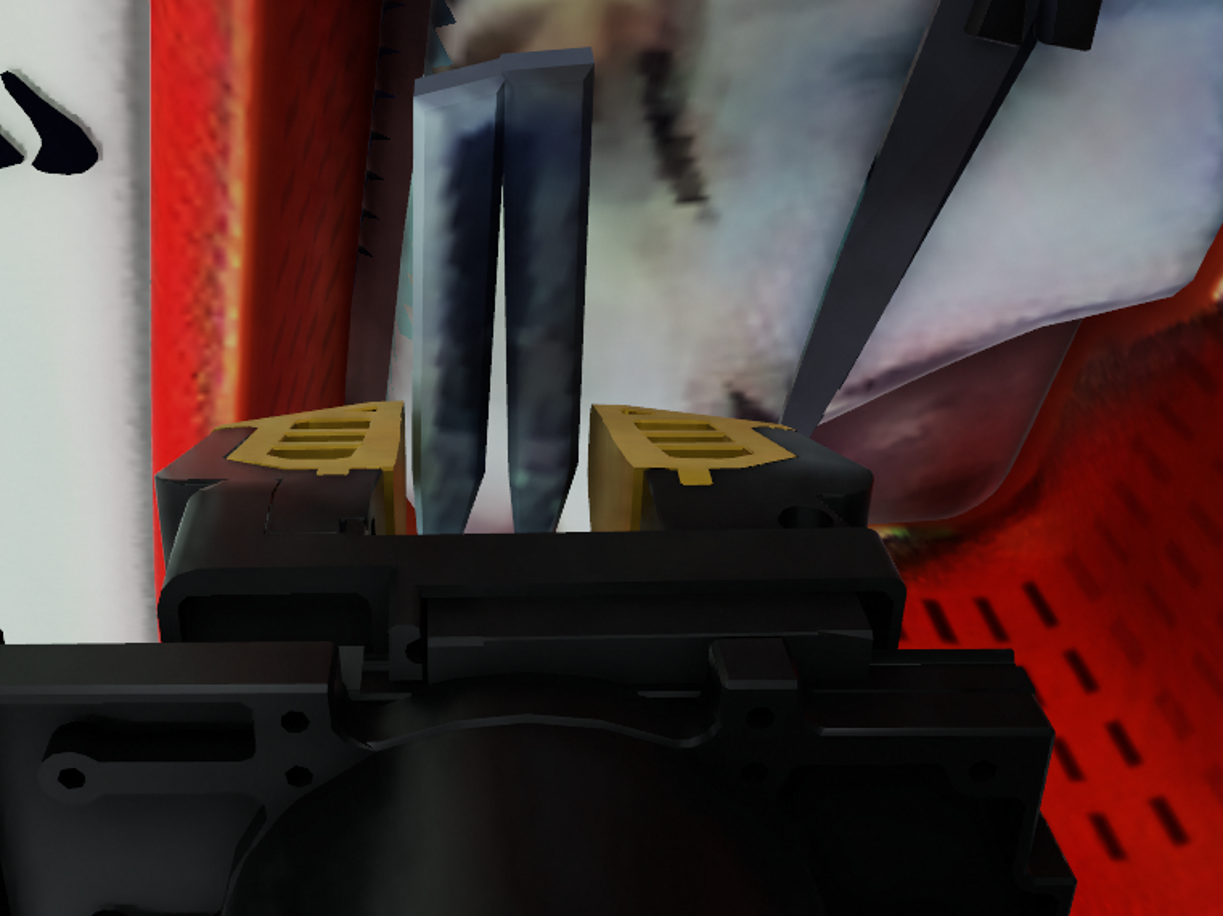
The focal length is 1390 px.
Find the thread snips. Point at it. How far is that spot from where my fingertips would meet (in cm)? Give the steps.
Where the fingertips would meet: pixel (496, 447), depth ≈ 22.1 cm
Thread snips: pixel (505, 124), depth ≈ 18.7 cm
Forward = object depth - fingertip depth = 18.7 - 22.1 = -3.4 cm
Right of the fingertips ≈ 0.0 cm
Down from the fingertips ≈ -4.6 cm
Total distance = sqrt(forward^2 + right^2 + down^2) = sqrt((-3.4)^2 + 0.0^2 + (-4.6)^2) = 5.7 cm
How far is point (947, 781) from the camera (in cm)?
12.7
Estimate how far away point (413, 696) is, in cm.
12.4
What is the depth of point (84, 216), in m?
0.246
